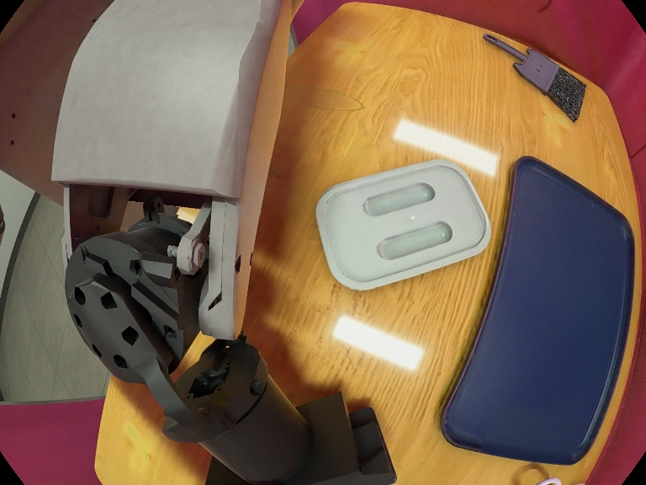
Depth to the hand brush at (538, 65), please. Measure in millimeters.
275 mm
Is the spot at (270, 403) or is the dark blue tray at (515, 361) the farther one from the camera?
the dark blue tray at (515, 361)
i need the depth for the toaster lid at (365, 231)
Measure in millimeters.
230 mm
